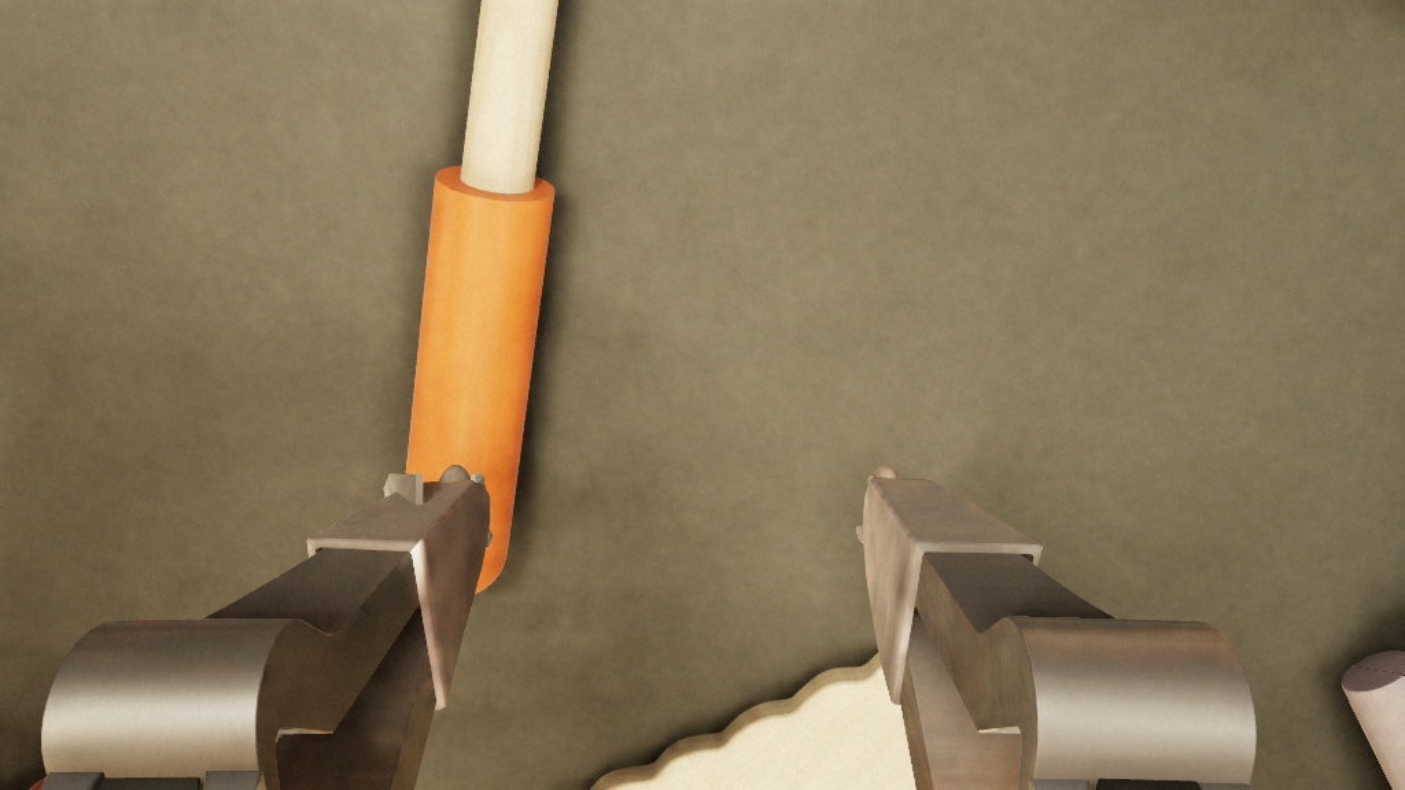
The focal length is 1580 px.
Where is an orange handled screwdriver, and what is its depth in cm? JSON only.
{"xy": [501, 306], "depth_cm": 26.2}
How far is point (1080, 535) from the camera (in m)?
0.30
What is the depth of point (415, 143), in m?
0.27
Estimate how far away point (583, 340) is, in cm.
28.5
